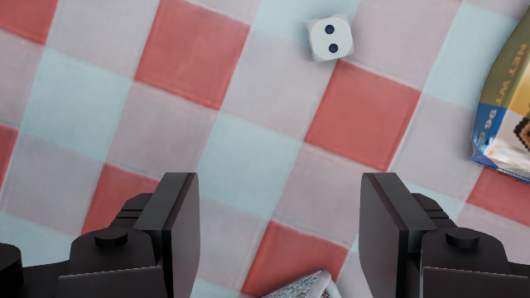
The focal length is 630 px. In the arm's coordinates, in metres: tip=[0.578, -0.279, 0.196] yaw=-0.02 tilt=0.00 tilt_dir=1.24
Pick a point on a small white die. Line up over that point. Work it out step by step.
Small white die: at (339, 36)
Spot straight below the gripper: (272, 101)
Error right in the picture ≈ 0.027 m
Error up in the picture ≈ 0.031 m
Picture right, in the arm's axes = (cos(yaw), sin(yaw)) = (cos(-0.02), sin(-0.02)) = (1.000, -0.020)
Picture up, in the arm's axes = (-sin(yaw), cos(yaw)) = (0.020, 1.000)
Move = error right · picture right + error up · picture up = 0.027 · (1.000, -0.020) + 0.031 · (0.020, 1.000) = (0.028, 0.030) m
Target = tip + move = (0.578, -0.279) + (0.028, 0.030) = (0.606, -0.249) m
Length of the move = √(0.028² + 0.030²) = 0.041 m
Lined up before moving (within 0.02 m)? 0.041 ≥ 0.02, so no
